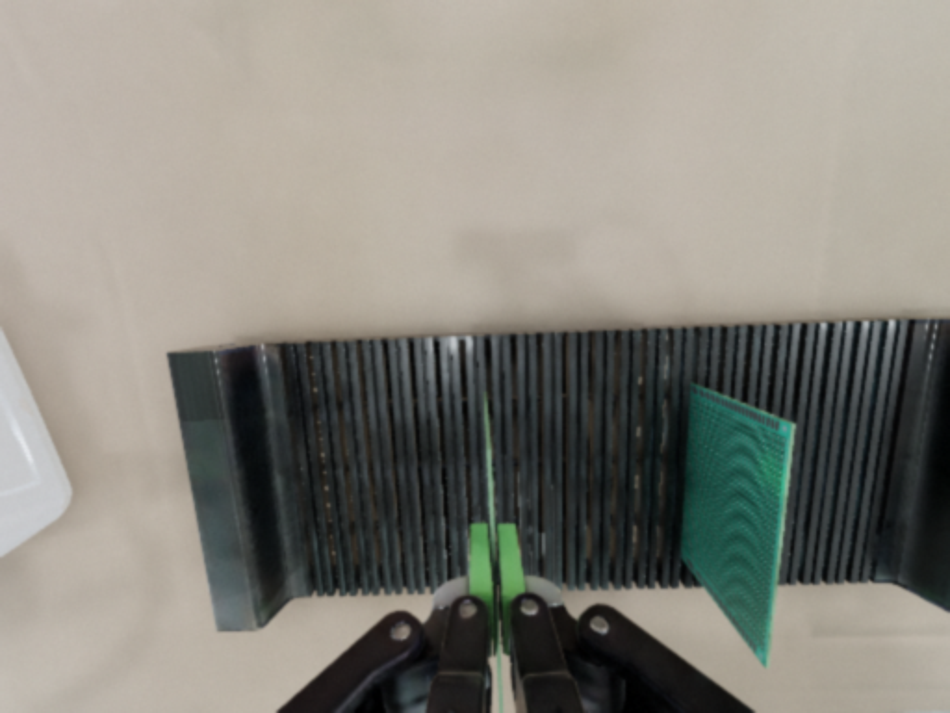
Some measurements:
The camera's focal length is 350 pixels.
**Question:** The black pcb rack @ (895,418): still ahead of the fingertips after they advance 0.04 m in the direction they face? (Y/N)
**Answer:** Y

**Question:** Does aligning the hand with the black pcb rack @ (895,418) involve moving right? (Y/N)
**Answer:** Y

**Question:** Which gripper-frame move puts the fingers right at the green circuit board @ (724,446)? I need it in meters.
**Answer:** Right 0.125 m; up 0.024 m; forward 0.047 m

